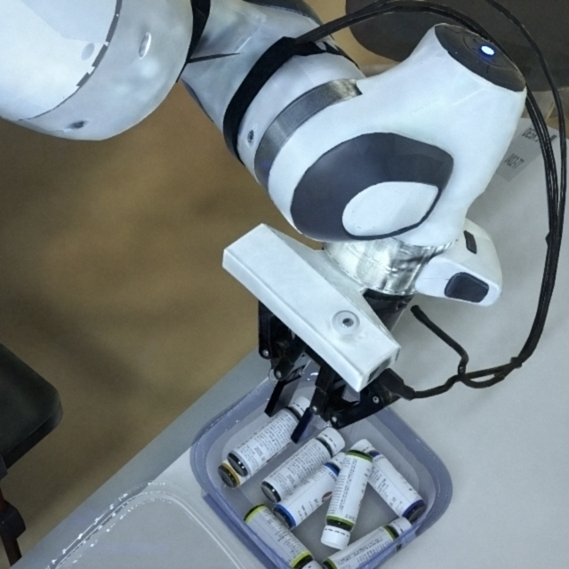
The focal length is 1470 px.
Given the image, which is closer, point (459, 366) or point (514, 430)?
point (459, 366)

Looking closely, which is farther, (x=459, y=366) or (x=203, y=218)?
(x=203, y=218)

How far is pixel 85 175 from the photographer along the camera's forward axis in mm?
2358

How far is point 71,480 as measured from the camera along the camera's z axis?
203.2 cm

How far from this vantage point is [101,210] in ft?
7.60

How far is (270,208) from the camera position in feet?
7.61

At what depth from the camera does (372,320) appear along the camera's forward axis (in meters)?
0.98

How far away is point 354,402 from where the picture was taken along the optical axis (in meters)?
1.12

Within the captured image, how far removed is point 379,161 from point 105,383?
1298mm

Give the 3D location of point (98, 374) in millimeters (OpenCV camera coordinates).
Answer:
(-270, 131, 2135)

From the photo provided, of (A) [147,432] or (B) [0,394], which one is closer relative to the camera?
(B) [0,394]

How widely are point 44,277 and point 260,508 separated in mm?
1132

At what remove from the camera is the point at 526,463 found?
4.037ft

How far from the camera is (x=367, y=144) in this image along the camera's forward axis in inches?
34.72

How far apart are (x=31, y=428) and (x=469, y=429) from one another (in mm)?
368

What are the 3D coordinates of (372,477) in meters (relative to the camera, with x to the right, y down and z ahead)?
(0.071, 0.157, 1.198)

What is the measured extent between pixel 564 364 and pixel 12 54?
74.1 centimetres
